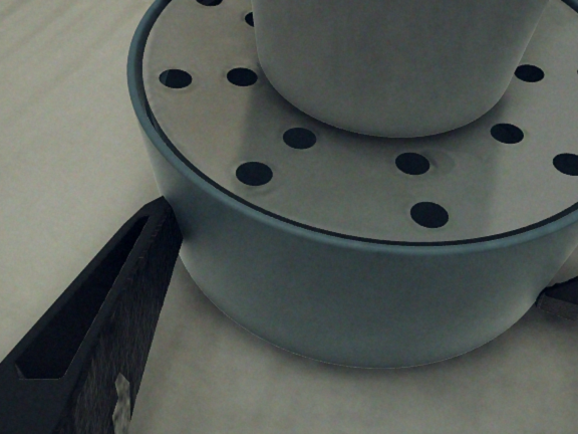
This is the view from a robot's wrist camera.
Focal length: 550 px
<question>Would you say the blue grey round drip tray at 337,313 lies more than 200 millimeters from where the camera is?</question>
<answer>Nope</answer>
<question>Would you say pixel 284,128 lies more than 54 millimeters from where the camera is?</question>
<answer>Yep</answer>
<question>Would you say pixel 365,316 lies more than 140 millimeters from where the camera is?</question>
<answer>Nope</answer>
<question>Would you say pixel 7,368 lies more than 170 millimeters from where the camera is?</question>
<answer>Nope</answer>
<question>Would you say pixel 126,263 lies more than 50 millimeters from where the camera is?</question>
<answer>Yep</answer>
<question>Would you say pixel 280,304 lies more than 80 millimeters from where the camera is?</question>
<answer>Yep</answer>
